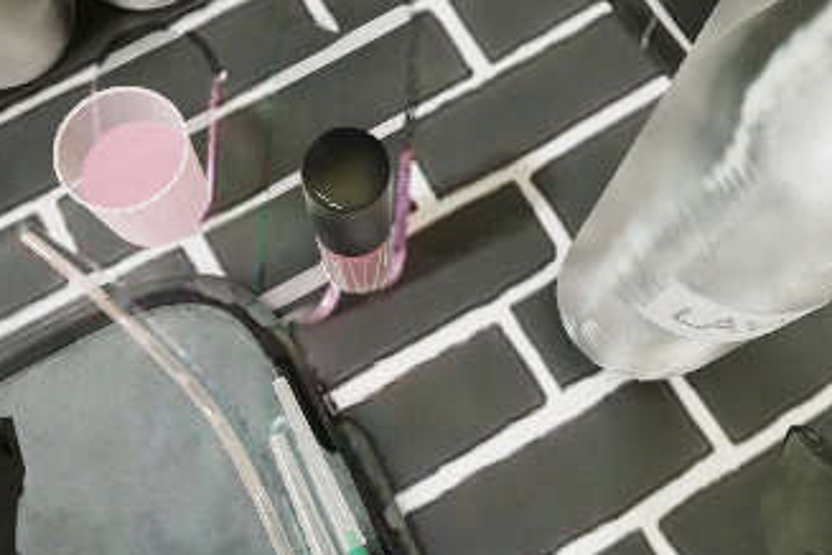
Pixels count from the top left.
The horizontal offset in the image from the tool tip to the clear pinkish tube is 122 mm to the left.
The forward distance from the fingertips along the gripper's axis to the clear cup is 204 mm.
Horizontally, the clear cup is offset from the gripper to the left.
